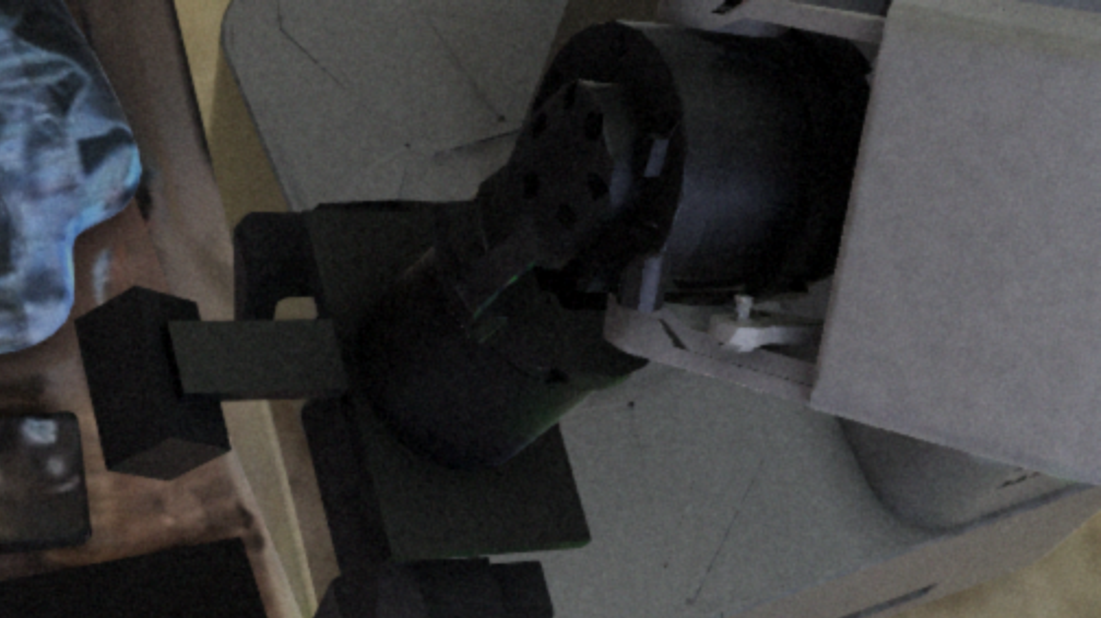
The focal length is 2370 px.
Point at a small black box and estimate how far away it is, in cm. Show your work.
Position in the image: (14, 494)
Edge pixels: (10, 417), (25, 552)
Apparent span = sqrt((25 - 10)^2 + (552 - 417)^2) = 136 px
Physical span: about 4.9 cm
Depth = focal length * physical span / apparent span = 2370 * 4.9 / 136 = 85.4 cm
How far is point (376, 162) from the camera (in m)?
1.498
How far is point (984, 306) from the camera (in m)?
0.503
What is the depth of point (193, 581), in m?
0.833
